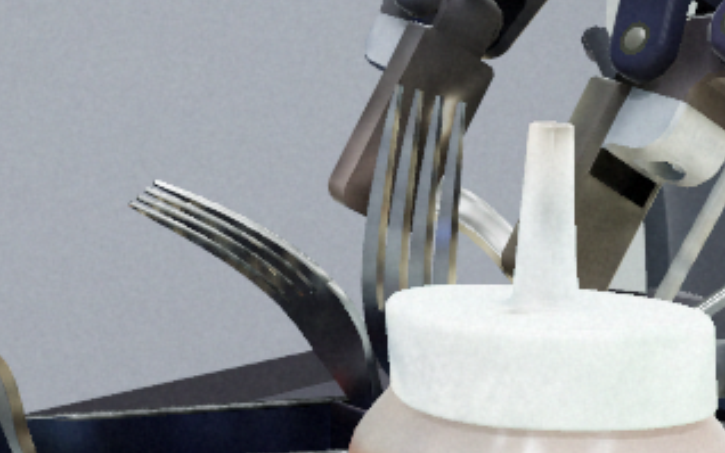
**Could you estimate how far the metal rod located at (x=701, y=224) is from the camera, in meters?**
0.394

**Judging from the image, how far is the surface at (x=671, y=167) from the fork located at (x=384, y=281), in meters?**
0.057

**depth from camera for the fork located at (x=384, y=281)
Use meters.**
0.320

**How far do you reckon the metal rod located at (x=701, y=224) is from the surface at (x=612, y=235), in meters?**
0.098

